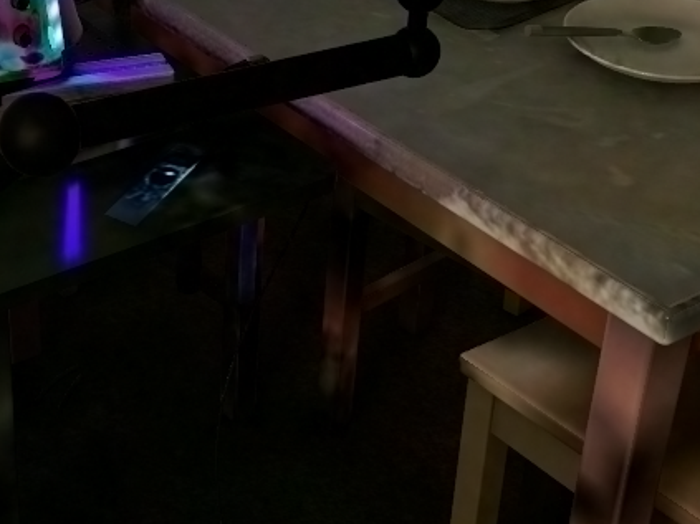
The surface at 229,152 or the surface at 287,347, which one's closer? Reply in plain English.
The surface at 229,152.
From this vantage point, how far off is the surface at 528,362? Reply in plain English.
1.79 m or so.
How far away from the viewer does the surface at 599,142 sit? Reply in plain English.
Roughly 1.55 m.
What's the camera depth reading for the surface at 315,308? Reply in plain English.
Depth: 2.64 m.
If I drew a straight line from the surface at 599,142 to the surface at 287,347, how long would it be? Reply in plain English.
Looks like 1.07 m.
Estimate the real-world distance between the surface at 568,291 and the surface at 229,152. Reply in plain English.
That's roughly 0.33 m.
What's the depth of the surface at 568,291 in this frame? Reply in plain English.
Looks like 1.46 m.
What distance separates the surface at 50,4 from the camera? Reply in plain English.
About 1.50 m from the camera.
